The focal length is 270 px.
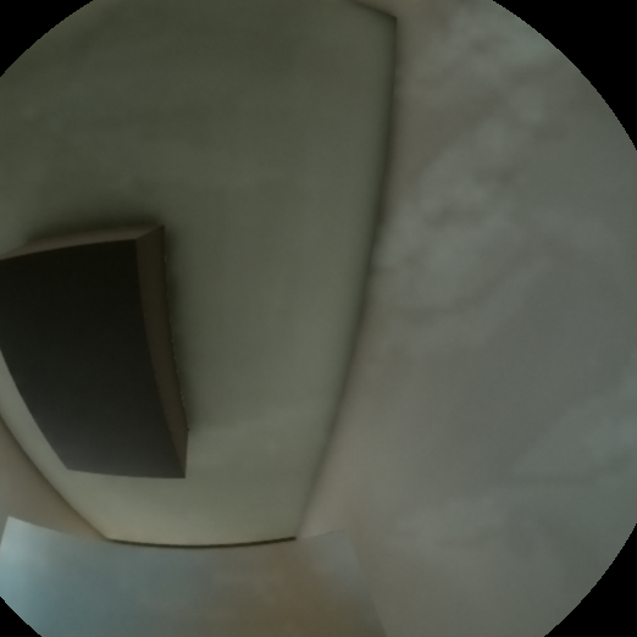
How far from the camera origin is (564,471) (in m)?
0.037

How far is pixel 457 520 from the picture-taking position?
65mm

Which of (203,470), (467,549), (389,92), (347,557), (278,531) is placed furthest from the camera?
(278,531)

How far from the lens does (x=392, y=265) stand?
4.47 inches

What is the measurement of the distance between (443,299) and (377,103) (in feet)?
0.307

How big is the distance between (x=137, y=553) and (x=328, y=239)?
0.707 feet

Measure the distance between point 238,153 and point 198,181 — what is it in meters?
0.019

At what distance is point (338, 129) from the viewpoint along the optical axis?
0.097 metres

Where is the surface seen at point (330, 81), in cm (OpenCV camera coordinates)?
(0.8, -10.3, 8.5)

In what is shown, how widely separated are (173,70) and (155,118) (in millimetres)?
24

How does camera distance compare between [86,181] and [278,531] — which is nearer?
[86,181]

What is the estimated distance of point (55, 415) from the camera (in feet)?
0.238

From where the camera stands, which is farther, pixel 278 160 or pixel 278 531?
pixel 278 531

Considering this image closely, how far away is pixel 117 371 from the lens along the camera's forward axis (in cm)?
7.7

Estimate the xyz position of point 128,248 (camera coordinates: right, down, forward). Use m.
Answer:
(-0.054, -0.021, 0.063)

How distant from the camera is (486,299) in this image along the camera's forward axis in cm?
6.8

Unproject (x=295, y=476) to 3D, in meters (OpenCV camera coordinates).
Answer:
(-0.016, 0.129, 0.195)

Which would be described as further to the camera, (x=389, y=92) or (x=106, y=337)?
(x=389, y=92)

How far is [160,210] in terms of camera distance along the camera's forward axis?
0.295ft

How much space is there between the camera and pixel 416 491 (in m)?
0.088

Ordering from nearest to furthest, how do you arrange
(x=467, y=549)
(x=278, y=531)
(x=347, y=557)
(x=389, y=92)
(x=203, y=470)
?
(x=467, y=549) → (x=389, y=92) → (x=347, y=557) → (x=203, y=470) → (x=278, y=531)

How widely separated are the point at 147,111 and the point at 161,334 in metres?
0.094

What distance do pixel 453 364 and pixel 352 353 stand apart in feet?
0.250
